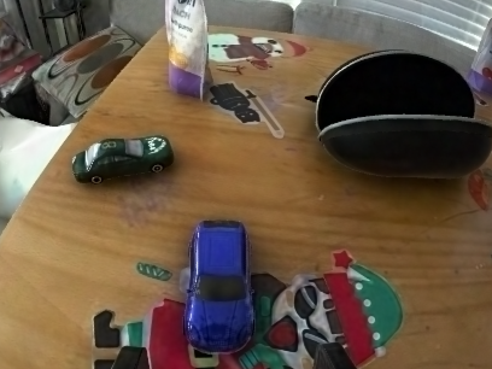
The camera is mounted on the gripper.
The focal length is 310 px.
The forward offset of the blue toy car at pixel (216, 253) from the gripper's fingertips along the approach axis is 6.3 centimetres.
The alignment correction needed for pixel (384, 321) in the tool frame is 8.6 centimetres to the right and 2.5 centimetres down.
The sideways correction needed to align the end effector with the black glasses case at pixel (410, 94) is 17.6 centimetres to the right.
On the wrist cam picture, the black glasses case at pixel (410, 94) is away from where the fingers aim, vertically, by 11.8 centimetres up.
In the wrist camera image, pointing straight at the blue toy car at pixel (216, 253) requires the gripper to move up.
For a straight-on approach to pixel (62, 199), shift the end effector 11.0 centimetres to the left and 3.3 centimetres up.
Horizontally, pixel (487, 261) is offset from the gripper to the right.
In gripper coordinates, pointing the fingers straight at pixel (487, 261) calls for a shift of 18.8 centimetres to the right and 1.2 centimetres down.
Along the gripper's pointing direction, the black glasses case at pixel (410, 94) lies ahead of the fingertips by 16.5 centimetres.
